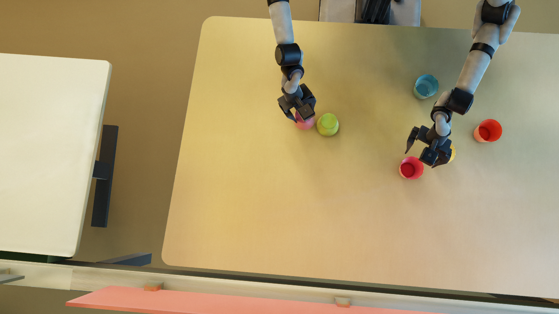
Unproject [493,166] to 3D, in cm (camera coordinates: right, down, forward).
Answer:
(72.3, 3.2, 169.5)

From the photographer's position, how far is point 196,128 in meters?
1.758

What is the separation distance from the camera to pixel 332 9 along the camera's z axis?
236.3 centimetres

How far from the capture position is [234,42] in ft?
5.865

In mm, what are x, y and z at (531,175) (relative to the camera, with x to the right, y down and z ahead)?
(847, 64, 1685)

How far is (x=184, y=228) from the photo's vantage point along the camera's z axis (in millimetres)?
1719

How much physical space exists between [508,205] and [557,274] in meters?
0.270

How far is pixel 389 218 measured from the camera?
1.691m

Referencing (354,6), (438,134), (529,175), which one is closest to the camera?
(438,134)

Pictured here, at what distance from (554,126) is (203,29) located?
49.72 inches

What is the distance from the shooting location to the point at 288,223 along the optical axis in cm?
170.5

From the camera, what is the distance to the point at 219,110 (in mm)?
1761

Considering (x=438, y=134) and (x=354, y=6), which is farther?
(x=354, y=6)

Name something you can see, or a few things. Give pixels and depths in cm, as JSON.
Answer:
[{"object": "red plastic cup", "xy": [495, 131], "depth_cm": 166.5}, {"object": "blue plastic cup", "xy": [425, 86], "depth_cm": 169.8}, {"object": "green plastic cup", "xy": [330, 128], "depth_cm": 165.4}]

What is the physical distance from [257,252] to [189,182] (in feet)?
1.107

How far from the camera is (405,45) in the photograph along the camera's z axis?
1.757 m

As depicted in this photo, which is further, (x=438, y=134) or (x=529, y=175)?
(x=529, y=175)

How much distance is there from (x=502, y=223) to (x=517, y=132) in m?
0.313
